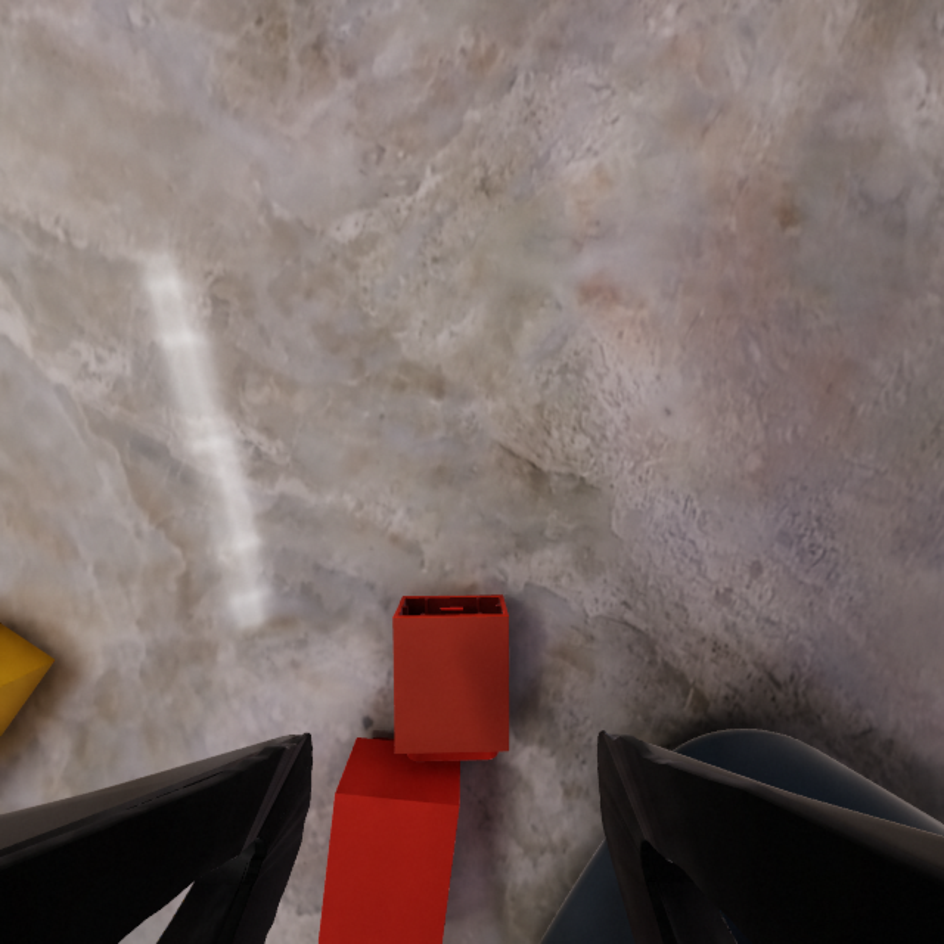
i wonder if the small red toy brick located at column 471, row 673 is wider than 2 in no
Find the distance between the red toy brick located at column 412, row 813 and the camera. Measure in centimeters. 9.5 cm
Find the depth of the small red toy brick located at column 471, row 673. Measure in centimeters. 10.3 cm
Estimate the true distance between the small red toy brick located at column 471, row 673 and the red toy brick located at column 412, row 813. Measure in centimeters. 3.6 cm
